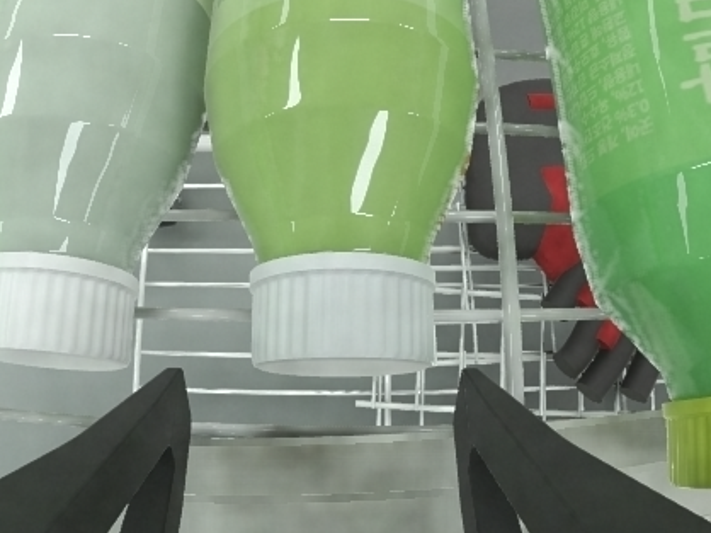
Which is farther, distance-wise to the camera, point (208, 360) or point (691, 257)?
point (208, 360)

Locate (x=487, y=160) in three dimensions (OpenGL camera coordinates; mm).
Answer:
(85, 67, -397)

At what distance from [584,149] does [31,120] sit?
0.10 meters

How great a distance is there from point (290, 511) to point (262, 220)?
58mm

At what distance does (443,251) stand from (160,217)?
31.4cm

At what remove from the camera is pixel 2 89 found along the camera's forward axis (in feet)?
0.30

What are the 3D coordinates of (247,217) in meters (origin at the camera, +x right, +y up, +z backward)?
(-0.018, 0.008, -0.105)

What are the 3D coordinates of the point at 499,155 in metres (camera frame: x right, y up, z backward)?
(0.034, 0.026, -0.146)

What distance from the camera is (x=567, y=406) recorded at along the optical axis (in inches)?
19.87

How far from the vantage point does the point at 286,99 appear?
0.09 m

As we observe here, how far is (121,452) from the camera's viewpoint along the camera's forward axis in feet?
0.25

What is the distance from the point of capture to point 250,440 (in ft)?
0.39

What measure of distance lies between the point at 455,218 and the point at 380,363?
58 mm

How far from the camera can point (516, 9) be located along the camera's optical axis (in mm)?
603

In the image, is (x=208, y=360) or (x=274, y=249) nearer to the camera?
(x=274, y=249)

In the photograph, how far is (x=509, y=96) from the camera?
0.41 metres

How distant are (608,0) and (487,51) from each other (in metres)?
0.05

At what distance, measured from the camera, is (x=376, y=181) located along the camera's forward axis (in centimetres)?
9.6

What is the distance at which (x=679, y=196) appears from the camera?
0.09m

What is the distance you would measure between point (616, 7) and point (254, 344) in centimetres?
8.8
